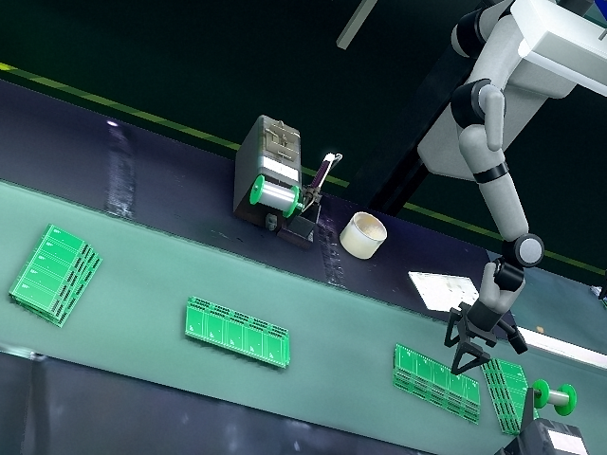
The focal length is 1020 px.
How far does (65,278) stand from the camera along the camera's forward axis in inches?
66.24

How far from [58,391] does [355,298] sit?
73.6 cm

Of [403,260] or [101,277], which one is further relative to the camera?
[403,260]

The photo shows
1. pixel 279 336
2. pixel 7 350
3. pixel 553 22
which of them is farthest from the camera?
pixel 279 336

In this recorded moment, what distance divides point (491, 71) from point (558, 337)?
0.757 metres

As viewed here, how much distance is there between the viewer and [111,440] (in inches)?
59.10

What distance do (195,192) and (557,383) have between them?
0.890 metres

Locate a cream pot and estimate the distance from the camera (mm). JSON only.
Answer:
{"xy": [371, 236], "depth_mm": 2216}

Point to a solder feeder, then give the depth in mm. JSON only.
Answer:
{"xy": [564, 440], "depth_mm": 1815}

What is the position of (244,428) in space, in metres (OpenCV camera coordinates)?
(-0.096, 0.326, 1.651)

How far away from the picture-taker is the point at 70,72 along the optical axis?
3465mm

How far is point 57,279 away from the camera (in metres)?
1.671

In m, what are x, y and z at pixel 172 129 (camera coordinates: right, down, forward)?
(-0.454, -0.340, 3.529)

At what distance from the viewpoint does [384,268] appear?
2191 millimetres

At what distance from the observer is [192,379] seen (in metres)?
1.682

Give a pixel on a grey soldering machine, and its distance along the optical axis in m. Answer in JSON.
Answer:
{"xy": [277, 191], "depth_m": 1.943}

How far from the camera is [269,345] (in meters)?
1.818

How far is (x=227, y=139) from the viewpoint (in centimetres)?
365.8

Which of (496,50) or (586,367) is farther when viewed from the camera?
(586,367)

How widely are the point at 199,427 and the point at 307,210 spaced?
2.097 feet
